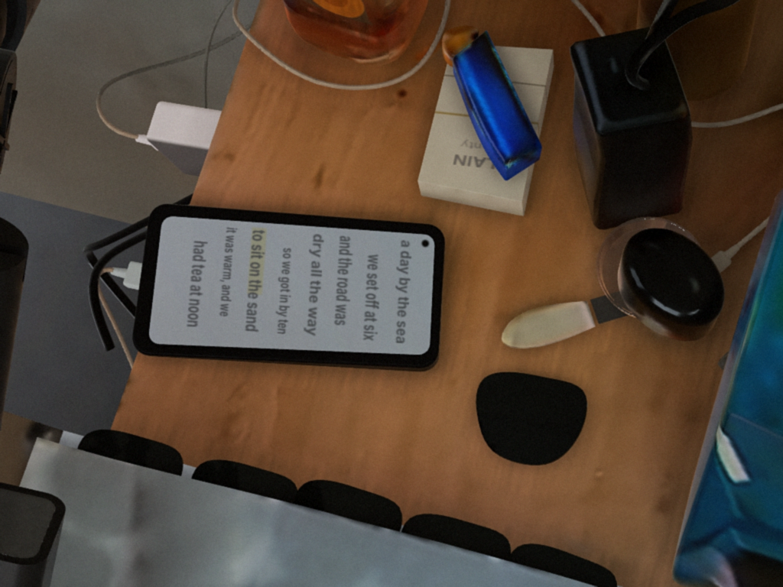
The real-world length of the black phone comes to approximately 6.4 inches.
The real-world width of the blue lighter is close to 1.1 inches.
The width across the black phone works out to 3.3 inches.
The real-world width of the round black-topped container at pixel (672,295) is close to 2.2 inches.
